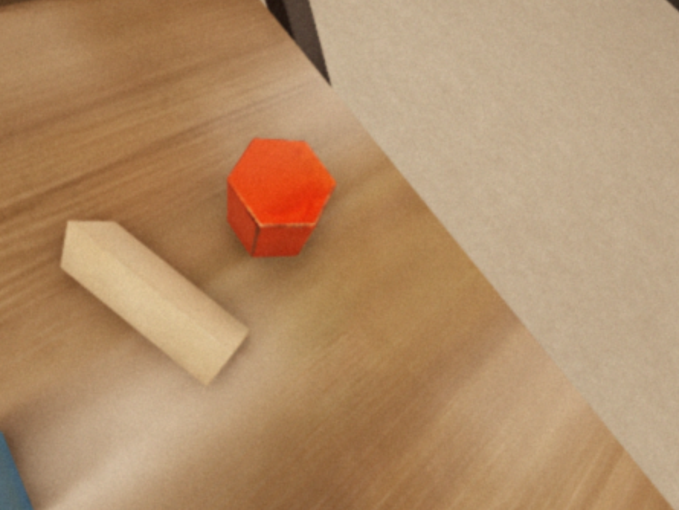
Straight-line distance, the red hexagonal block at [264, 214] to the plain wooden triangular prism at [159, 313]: 0.05 m.
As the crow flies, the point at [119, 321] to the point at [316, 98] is 0.15 m.
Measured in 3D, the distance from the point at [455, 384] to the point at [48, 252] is 0.19 m.
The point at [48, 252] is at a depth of 0.13 m.
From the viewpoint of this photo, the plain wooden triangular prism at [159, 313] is 0.12 m away.
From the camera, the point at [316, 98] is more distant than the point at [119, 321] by 0.06 m.
